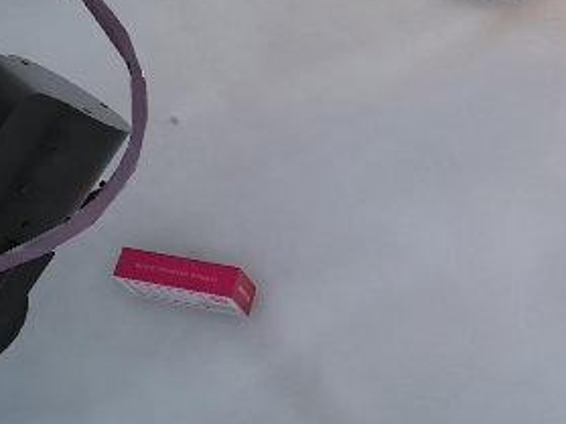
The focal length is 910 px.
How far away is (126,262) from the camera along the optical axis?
50.0 centimetres

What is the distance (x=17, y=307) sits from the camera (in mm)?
396

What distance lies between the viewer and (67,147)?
14.57 inches

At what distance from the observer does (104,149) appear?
0.381 meters

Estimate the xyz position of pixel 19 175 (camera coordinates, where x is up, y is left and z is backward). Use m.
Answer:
(0.015, 0.100, -0.369)

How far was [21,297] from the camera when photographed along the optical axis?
39.4cm

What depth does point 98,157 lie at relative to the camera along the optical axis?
381mm

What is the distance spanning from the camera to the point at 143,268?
1.630ft

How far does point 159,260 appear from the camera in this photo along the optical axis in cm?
49.6

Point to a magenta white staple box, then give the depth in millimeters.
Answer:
[161, 278], 492 millimeters

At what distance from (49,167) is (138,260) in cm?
13.6

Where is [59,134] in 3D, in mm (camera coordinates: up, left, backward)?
(30, 85, -367)
